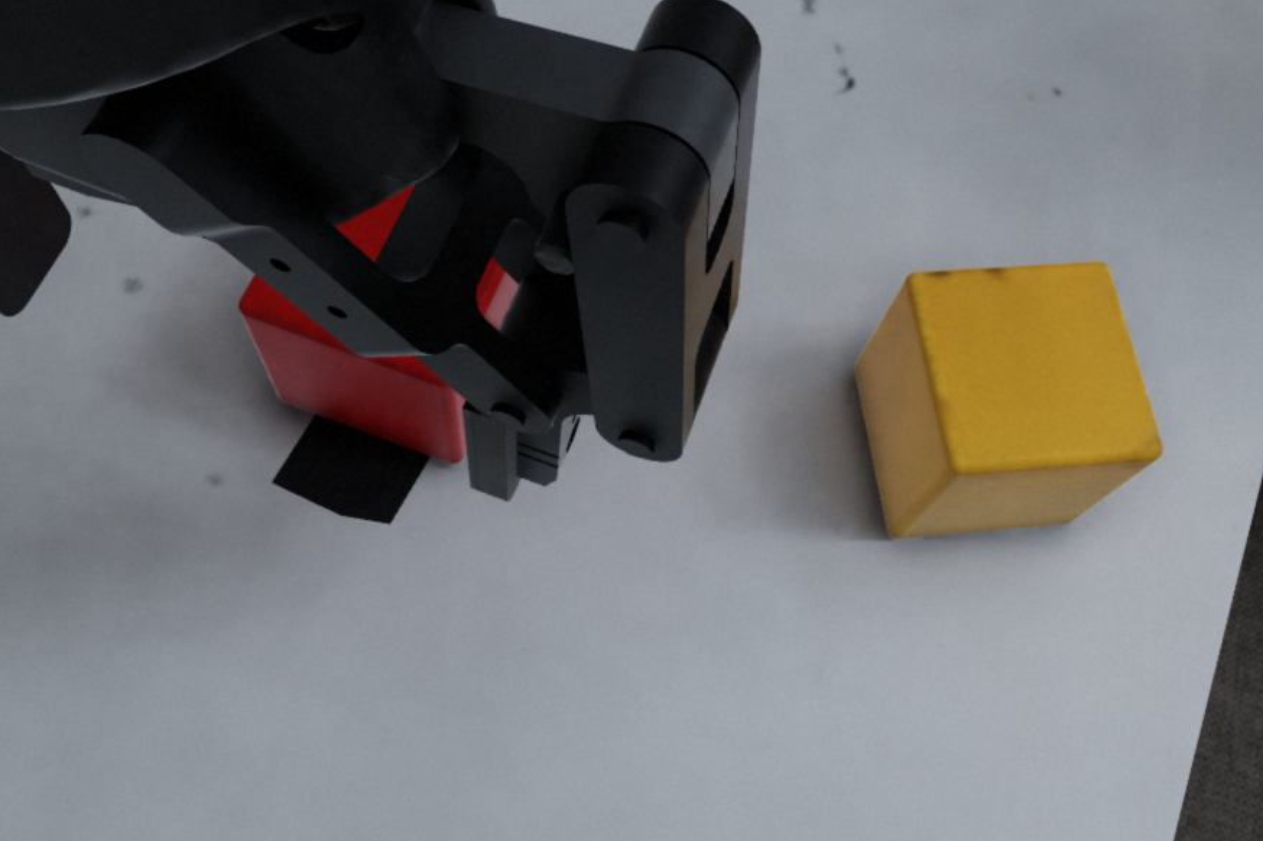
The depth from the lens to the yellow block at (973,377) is 24.8cm.
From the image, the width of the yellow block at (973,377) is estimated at 6.4cm.
